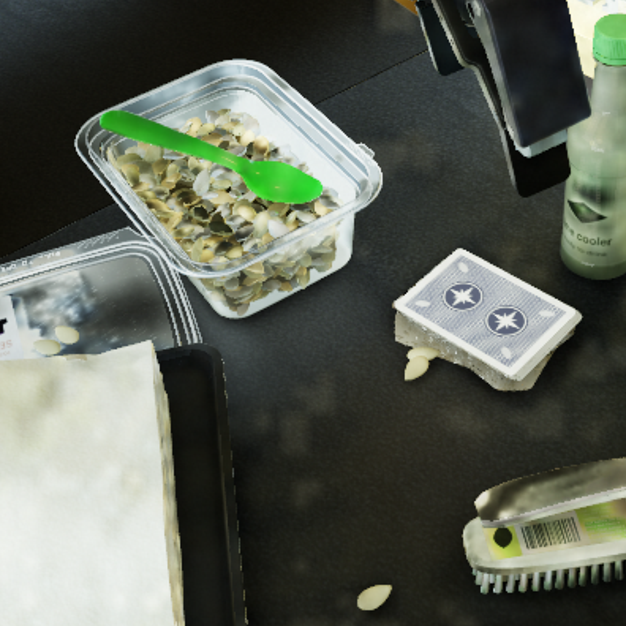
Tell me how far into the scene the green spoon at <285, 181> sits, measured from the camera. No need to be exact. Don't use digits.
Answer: Seventy-one centimetres.
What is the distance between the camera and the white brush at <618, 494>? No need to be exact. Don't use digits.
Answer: Fifty-one centimetres.
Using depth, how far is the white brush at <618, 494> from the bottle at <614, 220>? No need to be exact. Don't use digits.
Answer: Twenty centimetres.
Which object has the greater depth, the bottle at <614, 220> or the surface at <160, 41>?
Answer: The surface at <160, 41>.
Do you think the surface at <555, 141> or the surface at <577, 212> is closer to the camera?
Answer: The surface at <555, 141>.
